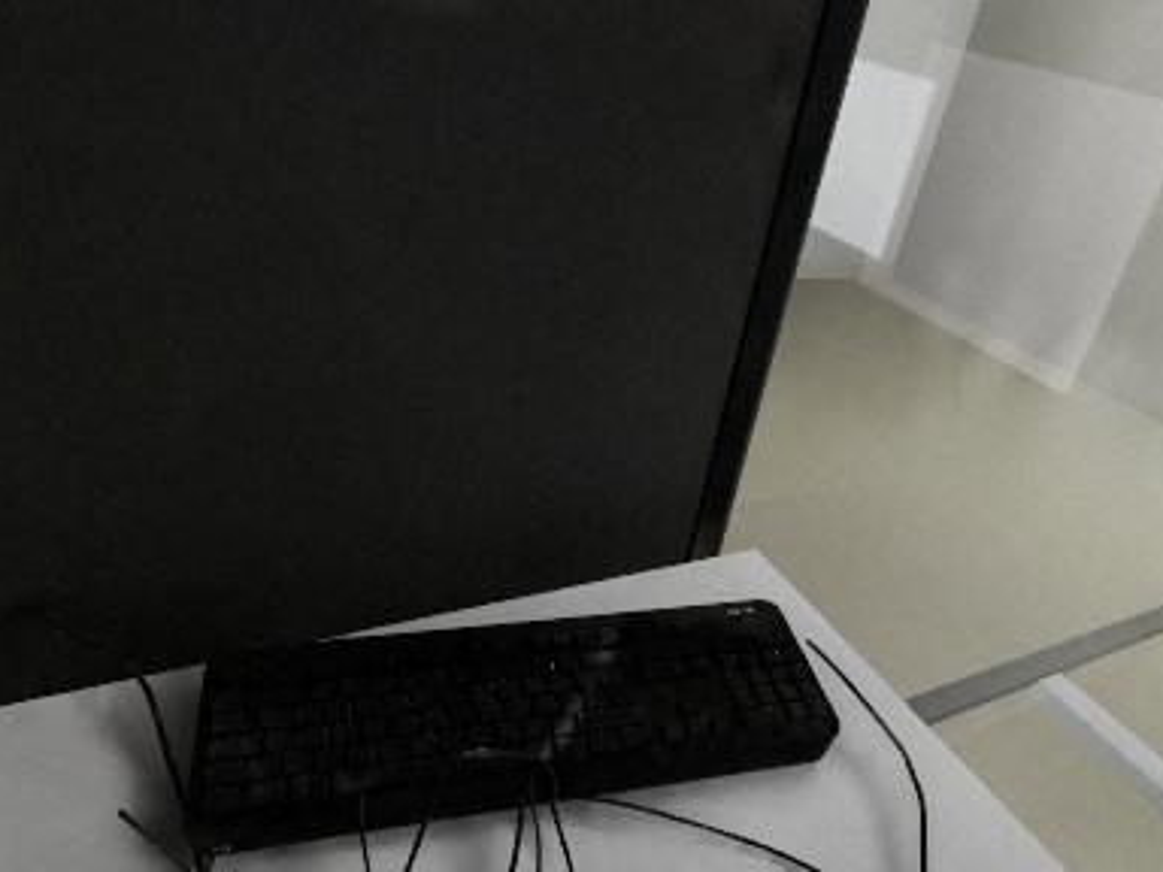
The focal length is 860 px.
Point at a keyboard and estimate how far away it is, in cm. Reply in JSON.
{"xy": [522, 688], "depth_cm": 63.5}
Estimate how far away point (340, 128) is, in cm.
56.0
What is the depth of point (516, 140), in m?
0.626
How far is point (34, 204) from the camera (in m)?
0.496
